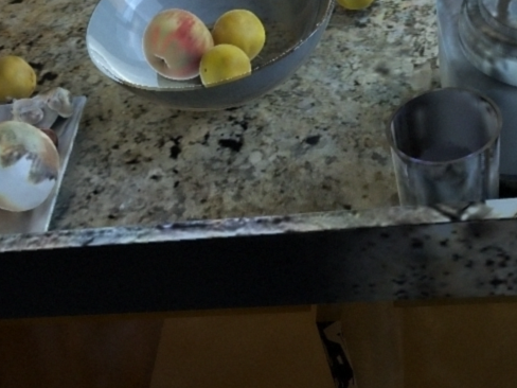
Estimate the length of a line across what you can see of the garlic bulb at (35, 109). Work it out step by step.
Physical span ≈ 7.1 cm
Opposite edges: (13, 114), (74, 103)
Span in pixels = √((74 - 13)² + (114 - 103)²) = 62 px
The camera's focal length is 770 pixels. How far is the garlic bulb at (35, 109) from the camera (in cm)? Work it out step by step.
Depth = focal length × physical span / span in pixels = 770 × 7.1 / 62 = 88.2 cm
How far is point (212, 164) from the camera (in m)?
0.861
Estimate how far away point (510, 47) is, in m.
0.643
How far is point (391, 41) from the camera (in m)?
0.939
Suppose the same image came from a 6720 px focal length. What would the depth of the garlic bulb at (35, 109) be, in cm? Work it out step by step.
Depth = focal length × physical span / span in pixels = 6720 × 7.1 / 62 = 769.5 cm
